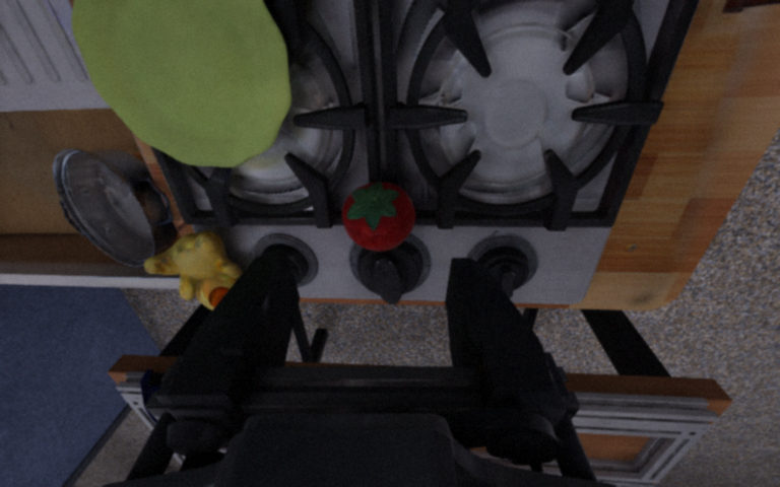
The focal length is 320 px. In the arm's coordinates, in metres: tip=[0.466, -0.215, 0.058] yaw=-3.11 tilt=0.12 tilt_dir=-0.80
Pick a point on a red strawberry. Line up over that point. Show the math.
Red strawberry: pixel (376, 222)
Spot straight below the gripper: (388, 203)
Error right in the image ~ -0.005 m
Error up in the image ~ -0.007 m
Image right, in the arm's axes = (cos(yaw), sin(yaw)) = (cos(-3.11), sin(-3.11)) = (-1.000, -0.032)
Image up, in the arm's axes = (-sin(yaw), cos(yaw)) = (0.032, -1.000)
Move = error right * image right + error up * image up = -0.005 * (-1.000, -0.032) + (-0.007) * (0.032, -1.000) = (0.005, 0.007) m
New position = tip + move = (0.466, -0.215) + (0.005, 0.007) = (0.471, -0.208) m
Length of the move = sqrt(0.005**2 + 0.007**2) = 0.009 m
Lined up before moving (within 0.02 m)? 0.009 < 0.02, so yes
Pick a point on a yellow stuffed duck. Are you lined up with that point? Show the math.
Yellow stuffed duck: pixel (213, 278)
Spot straight below the gripper: (388, 203)
Error right in the image ~ -0.124 m
Error up in the image ~ -0.070 m
Image right, in the arm's axes = (cos(yaw), sin(yaw)) = (cos(-3.11), sin(-3.11)) = (-1.000, -0.032)
Image up, in the arm's axes = (-sin(yaw), cos(yaw)) = (0.032, -1.000)
Move = error right * image right + error up * image up = -0.124 * (-1.000, -0.032) + (-0.070) * (0.032, -1.000) = (0.122, 0.074) m
New position = tip + move = (0.466, -0.215) + (0.122, 0.074) = (0.588, -0.141) m
Length of the move = sqrt(0.122**2 + 0.074**2) = 0.143 m
Lined up (within 0.02 m)? 0.143 >= 0.02, so no
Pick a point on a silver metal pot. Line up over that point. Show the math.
Silver metal pot: pixel (112, 188)
Spot straight below the gripper: (388, 203)
Error right in the image ~ -0.253 m
Error up in the image ~ -0.041 m (measured parallel to the ground, though from here the point appears above the landing spot)
Image right, in the arm's axes = (cos(yaw), sin(yaw)) = (cos(-3.11), sin(-3.11)) = (-1.000, -0.032)
Image up, in the arm's axes = (-sin(yaw), cos(yaw)) = (0.032, -1.000)
Move = error right * image right + error up * image up = -0.253 * (-1.000, -0.032) + (-0.041) * (0.032, -1.000) = (0.252, 0.049) m
New position = tip + move = (0.466, -0.215) + (0.252, 0.049) = (0.718, -0.166) m
Length of the move = sqrt(0.252**2 + 0.049**2) = 0.257 m
Lined up before moving (within 0.02 m)? 0.257 >= 0.02, so no
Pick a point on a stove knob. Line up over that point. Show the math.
Stove knob: pixel (393, 274)
Spot straight below the gripper: (388, 203)
Error right in the image ~ 0.002 m
Error up in the image ~ -0.059 m
Image right, in the arm's axes = (cos(yaw), sin(yaw)) = (cos(-3.11), sin(-3.11)) = (-1.000, -0.032)
Image up, in the arm's axes = (-sin(yaw), cos(yaw)) = (0.032, -1.000)
Move = error right * image right + error up * image up = 0.002 * (-1.000, -0.032) + (-0.059) * (0.032, -1.000) = (-0.004, 0.059) m
New position = tip + move = (0.466, -0.215) + (-0.004, 0.059) = (0.462, -0.156) m
Length of the move = sqrt((-0.004)**2 + 0.059**2) = 0.059 m
Lined up before moving (within 0.02 m)? 0.059 >= 0.02, so no
